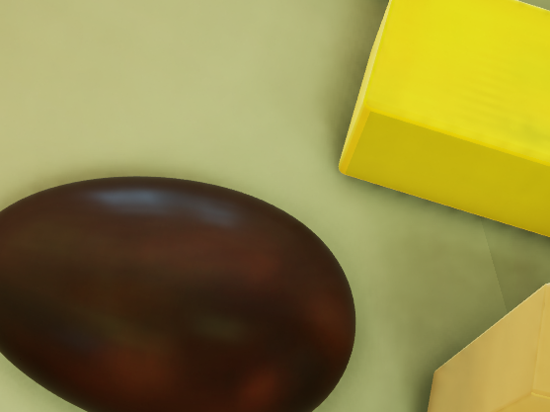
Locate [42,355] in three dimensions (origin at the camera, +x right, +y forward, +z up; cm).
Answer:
(-3.3, 13.7, -2.1)

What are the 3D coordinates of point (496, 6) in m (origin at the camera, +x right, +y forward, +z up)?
(0.038, 0.166, 0.034)

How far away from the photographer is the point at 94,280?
13.3 cm

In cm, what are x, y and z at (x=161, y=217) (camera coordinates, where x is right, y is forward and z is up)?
(-1.6, 13.7, -0.2)

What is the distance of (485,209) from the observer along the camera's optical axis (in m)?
0.179

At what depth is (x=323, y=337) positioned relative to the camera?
13.7 cm

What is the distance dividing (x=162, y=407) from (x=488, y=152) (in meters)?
0.068

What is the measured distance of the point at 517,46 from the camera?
16.3 cm

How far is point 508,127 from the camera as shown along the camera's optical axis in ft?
0.517

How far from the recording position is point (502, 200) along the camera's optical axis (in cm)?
17.3

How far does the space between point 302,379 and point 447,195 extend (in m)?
0.057

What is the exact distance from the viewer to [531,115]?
0.159 meters

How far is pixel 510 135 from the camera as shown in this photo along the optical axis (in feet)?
0.515

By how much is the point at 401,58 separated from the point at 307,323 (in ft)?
0.166

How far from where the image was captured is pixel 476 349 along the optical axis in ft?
0.473
